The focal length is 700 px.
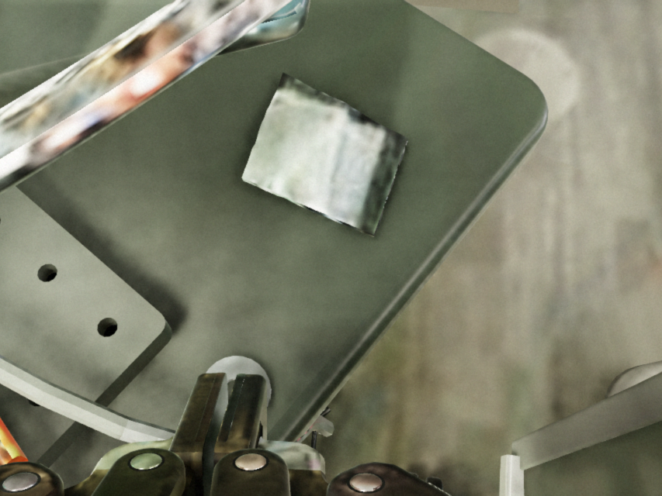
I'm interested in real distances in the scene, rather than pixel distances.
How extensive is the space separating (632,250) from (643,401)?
83.9 centimetres

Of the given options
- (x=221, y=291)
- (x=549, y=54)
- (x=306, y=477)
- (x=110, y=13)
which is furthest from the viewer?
(x=549, y=54)

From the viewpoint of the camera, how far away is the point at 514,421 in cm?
109.4

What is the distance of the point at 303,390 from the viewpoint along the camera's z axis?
20.0cm

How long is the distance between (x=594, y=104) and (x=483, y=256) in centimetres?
39.4

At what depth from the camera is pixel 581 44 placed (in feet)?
4.553

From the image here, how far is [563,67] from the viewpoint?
136.5 centimetres

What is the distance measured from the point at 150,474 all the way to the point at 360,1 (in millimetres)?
201

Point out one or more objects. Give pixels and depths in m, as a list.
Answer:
- small flat rectangle (310, 167): 0.225 m

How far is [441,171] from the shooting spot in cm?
23.0

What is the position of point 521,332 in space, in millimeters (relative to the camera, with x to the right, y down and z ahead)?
(313, 139, 1151)

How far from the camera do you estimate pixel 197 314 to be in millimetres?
209

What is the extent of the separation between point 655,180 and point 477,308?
0.418m

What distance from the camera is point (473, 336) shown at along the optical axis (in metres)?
1.147

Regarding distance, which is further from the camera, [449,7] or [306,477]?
[449,7]

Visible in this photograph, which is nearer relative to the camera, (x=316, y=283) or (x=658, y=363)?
(x=316, y=283)

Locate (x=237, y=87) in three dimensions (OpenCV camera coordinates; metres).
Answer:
(-0.032, -0.056, 0.242)

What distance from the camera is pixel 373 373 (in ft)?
3.674
